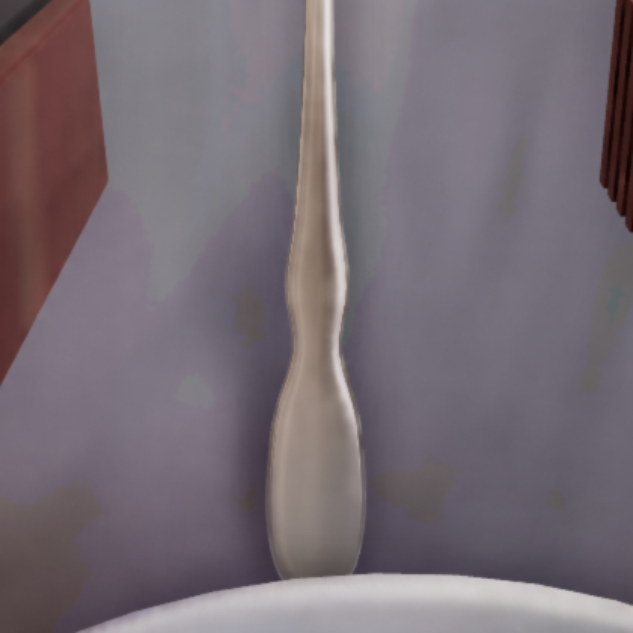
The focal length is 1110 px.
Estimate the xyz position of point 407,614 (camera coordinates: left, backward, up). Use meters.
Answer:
(-0.012, -0.150, -0.040)

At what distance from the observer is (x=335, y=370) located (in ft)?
0.53

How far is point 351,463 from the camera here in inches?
6.57

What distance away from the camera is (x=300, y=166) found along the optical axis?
150 mm

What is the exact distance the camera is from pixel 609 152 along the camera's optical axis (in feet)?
0.39

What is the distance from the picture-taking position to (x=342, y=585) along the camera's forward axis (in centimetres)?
14.9

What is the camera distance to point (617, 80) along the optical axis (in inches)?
4.54

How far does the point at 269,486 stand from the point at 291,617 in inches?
0.95

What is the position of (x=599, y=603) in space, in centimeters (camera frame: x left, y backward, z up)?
(-3.8, -15.0, -3.8)

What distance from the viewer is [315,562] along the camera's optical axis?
173mm

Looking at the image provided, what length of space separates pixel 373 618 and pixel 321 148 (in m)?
0.06

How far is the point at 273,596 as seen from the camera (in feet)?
0.49

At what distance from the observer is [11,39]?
9.7 cm

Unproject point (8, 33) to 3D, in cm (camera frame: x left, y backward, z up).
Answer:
(2.7, -9.8, 2.5)
